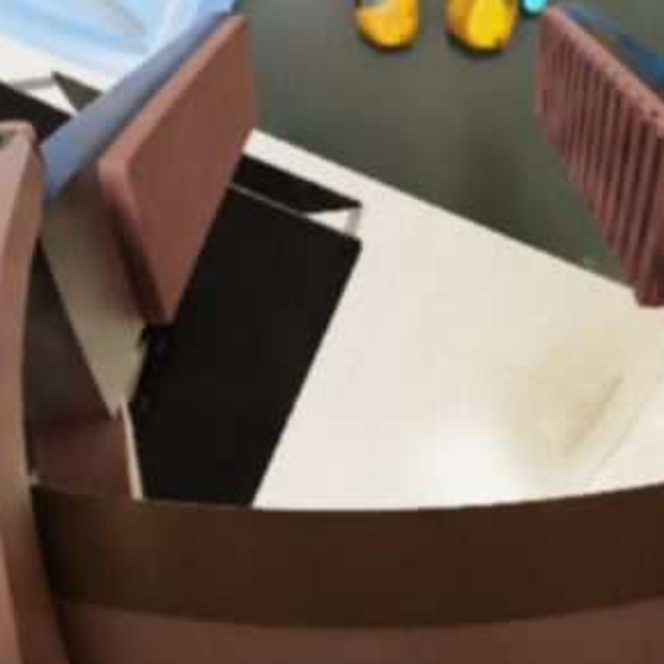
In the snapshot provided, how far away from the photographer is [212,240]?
76.6cm

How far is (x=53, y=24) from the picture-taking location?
0.18 metres

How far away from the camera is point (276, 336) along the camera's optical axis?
31.98 inches

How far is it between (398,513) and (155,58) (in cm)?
7.1

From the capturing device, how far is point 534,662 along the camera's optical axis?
0.061 ft

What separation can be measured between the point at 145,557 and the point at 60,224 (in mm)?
33

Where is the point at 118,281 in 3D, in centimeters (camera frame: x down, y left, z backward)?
(-0.4, 2.1, -5.9)

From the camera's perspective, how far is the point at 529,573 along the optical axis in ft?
0.07

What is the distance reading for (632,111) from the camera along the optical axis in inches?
2.30

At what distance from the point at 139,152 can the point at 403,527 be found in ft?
0.15

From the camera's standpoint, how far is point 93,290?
54 millimetres

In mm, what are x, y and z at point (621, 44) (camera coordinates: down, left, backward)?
(-36, -37, -69)

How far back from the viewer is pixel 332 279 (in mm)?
768

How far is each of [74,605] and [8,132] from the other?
3.9 centimetres

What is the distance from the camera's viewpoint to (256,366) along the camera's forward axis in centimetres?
83.6

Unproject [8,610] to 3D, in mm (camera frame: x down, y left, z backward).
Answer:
(9, 10, -17)
